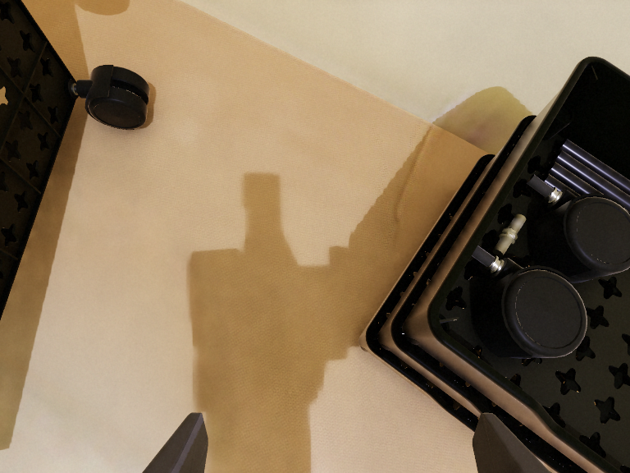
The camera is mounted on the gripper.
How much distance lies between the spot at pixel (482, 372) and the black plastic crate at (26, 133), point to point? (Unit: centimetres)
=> It's about 31.8 cm.
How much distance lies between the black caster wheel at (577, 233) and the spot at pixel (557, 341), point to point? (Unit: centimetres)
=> It's about 6.0 cm.
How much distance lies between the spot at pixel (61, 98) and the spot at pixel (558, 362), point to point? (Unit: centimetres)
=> It's about 39.2 cm.
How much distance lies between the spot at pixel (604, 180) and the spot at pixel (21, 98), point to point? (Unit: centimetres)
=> It's about 38.5 cm.
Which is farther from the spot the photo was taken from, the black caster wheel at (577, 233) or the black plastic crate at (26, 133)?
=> The black plastic crate, by depth.
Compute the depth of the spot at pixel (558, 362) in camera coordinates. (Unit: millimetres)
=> About 227 mm from the camera.
